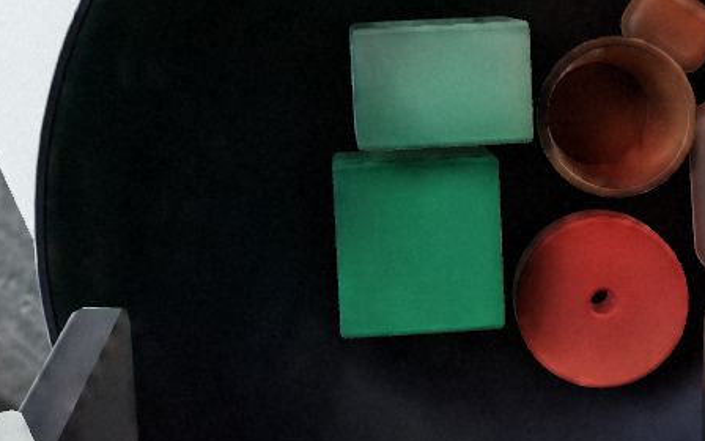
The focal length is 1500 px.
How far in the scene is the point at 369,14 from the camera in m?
0.300

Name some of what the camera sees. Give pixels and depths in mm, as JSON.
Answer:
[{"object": "red disc", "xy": [645, 268], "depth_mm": 295}, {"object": "orange toy cup", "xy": [612, 117], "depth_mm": 300}, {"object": "pale green block", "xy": [482, 60], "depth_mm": 269}]

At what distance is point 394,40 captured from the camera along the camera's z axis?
10.55 inches

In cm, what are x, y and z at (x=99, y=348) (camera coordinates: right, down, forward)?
(-2.8, 1.4, 16.9)

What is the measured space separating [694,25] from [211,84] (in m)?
0.093

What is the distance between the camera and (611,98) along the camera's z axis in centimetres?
30.0

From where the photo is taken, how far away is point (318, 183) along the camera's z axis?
1.002ft

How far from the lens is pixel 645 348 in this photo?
0.297m

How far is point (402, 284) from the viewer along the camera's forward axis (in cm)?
28.3

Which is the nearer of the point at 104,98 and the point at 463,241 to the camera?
the point at 104,98

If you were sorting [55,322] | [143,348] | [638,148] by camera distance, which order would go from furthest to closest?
[638,148]
[143,348]
[55,322]

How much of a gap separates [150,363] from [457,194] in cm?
6.4

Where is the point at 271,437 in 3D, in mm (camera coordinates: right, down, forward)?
(-15, 41, 292)

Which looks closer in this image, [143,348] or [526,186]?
[143,348]

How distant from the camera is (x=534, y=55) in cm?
30.2

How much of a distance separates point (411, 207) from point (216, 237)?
4.1 centimetres

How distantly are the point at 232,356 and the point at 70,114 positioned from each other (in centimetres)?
6.7

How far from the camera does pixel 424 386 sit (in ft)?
1.018
